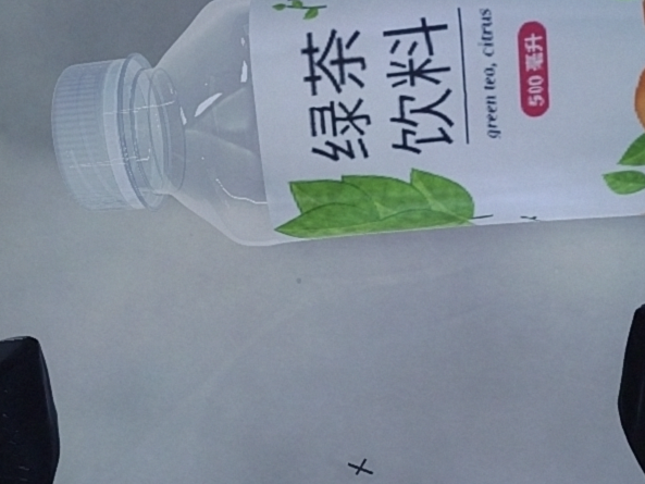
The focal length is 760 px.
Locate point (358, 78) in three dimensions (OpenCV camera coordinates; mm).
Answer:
(8, -36, 167)

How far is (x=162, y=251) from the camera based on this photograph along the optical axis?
0.24 m

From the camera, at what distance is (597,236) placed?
230 millimetres

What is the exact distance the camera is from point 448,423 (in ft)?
0.79

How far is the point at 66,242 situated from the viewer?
240mm

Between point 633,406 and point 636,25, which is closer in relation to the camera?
point 633,406

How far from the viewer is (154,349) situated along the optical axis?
24.4 centimetres

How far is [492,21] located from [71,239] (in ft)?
0.48

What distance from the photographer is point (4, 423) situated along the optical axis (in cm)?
10.3

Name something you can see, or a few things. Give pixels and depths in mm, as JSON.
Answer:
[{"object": "bottle", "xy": [497, 79], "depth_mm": 165}]

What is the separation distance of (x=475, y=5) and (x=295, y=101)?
0.143 ft

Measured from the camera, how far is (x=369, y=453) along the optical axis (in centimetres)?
24.5

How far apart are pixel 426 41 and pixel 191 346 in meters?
0.13

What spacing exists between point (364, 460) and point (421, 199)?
10.8 cm

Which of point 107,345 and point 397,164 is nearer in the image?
point 397,164

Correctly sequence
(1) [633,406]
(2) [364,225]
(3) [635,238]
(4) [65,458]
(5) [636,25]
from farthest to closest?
(4) [65,458] → (3) [635,238] → (2) [364,225] → (5) [636,25] → (1) [633,406]

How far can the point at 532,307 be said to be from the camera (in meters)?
0.23

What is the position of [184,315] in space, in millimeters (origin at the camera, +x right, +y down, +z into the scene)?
(-44, 24, 241)
